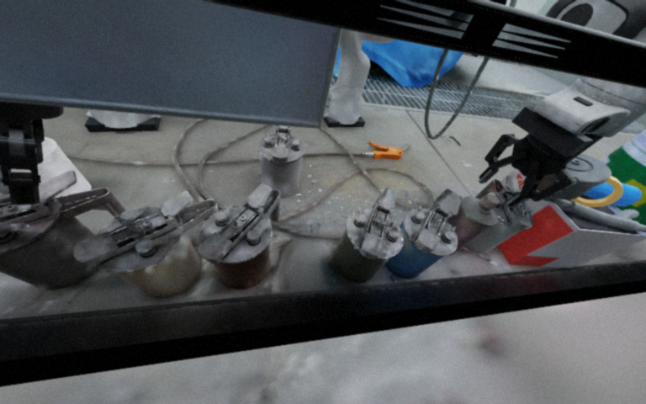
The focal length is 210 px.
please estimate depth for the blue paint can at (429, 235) 15.9 inches.
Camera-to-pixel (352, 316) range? 17.0 inches.
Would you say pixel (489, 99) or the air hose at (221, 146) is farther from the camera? Pixel (489, 99).
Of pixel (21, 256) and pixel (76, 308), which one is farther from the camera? Pixel (76, 308).
